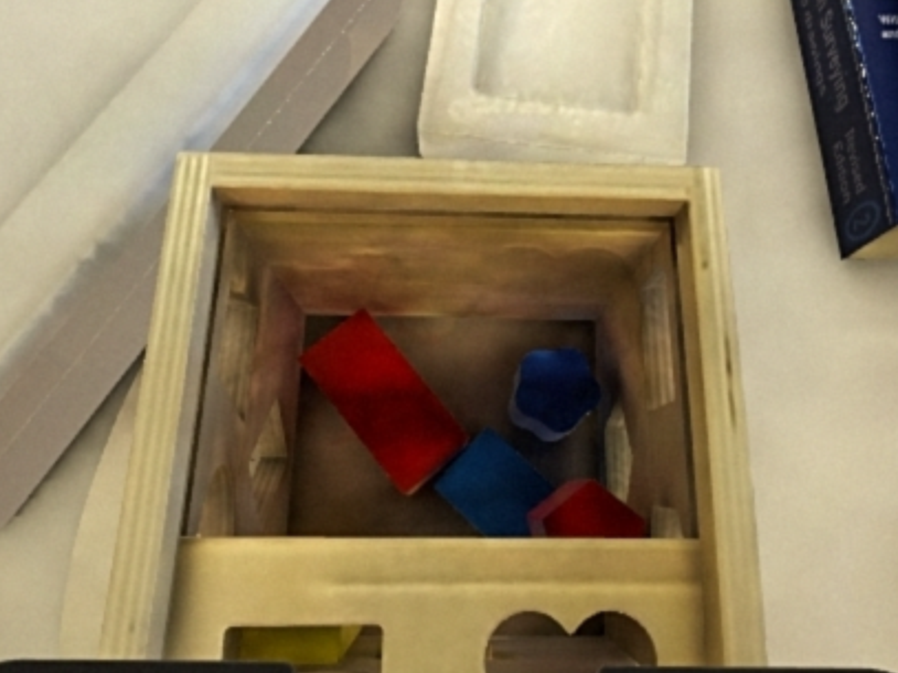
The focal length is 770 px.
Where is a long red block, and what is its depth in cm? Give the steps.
Location: (385, 393)
Edges: (330, 333), (439, 469)
Span in the image = √((439 − 330)² + (469 − 333)²) = 174 px
Actual span ≈ 6.3 cm
Depth = focal length × actual span / span in the image = 770 × 6.3 / 174 = 27.9 cm
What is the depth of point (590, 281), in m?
0.267
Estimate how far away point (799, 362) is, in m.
0.329
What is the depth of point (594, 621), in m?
0.286
